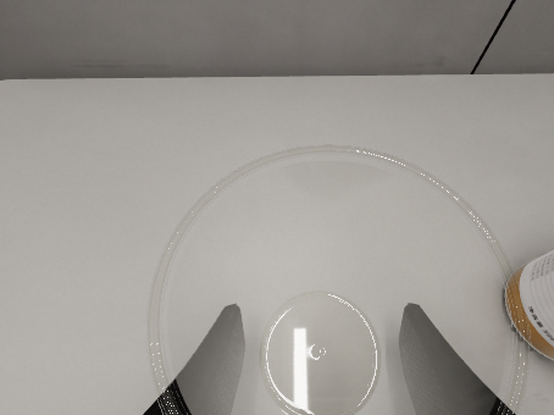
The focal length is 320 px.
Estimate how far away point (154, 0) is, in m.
0.206
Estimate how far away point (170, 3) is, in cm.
20.7
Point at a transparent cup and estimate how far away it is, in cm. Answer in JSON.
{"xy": [339, 274], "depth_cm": 13.5}
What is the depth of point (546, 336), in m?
0.139
